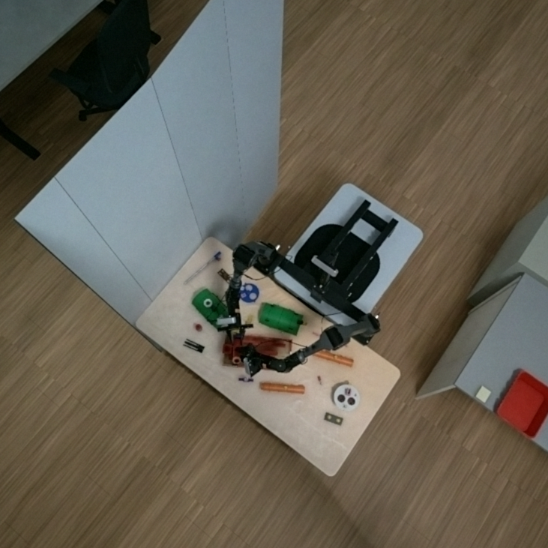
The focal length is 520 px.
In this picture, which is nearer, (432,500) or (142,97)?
(142,97)

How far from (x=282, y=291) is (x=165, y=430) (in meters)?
1.205

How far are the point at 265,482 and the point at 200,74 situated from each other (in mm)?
2283

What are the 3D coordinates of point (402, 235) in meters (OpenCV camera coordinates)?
(0.713, -0.211, 2.844)

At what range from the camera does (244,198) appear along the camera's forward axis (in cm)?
303.2

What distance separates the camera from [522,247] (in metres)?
2.813

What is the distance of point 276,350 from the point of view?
8.177 feet

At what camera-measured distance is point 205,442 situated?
308.6cm

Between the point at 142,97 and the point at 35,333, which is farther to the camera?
the point at 35,333

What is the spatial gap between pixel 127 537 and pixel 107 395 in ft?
2.660

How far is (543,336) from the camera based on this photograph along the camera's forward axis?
8.406 feet

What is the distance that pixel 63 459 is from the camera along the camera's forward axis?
9.994 ft

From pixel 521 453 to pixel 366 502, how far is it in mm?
991

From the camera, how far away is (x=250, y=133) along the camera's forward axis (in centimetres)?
256.0

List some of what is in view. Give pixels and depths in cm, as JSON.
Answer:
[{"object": "orange ribbed tube", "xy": [291, 390], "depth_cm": 242.3}, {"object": "green curved shell", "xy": [291, 318], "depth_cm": 251.6}, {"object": "red container", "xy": [523, 415], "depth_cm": 243.4}]

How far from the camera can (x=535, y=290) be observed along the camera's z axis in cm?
264.0

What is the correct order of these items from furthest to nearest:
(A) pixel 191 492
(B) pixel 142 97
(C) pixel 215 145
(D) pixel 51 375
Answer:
(D) pixel 51 375
(A) pixel 191 492
(C) pixel 215 145
(B) pixel 142 97

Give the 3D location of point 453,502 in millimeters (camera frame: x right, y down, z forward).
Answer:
(1046, 1336, 2993)
